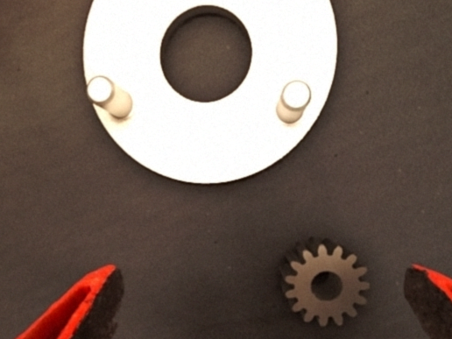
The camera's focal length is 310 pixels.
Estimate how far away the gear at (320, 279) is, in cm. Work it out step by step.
Real size ≈ 4.5 cm
Edge pixels: (287, 251), (354, 308)
Apparent size = √((354 − 287)² + (308 − 251)²) = 88 px
Depth = focal length × real size / apparent size = 310 × 4.5 / 88 = 15.9 cm
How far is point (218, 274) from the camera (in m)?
0.184
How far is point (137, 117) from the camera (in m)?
0.172
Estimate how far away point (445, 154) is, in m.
0.167
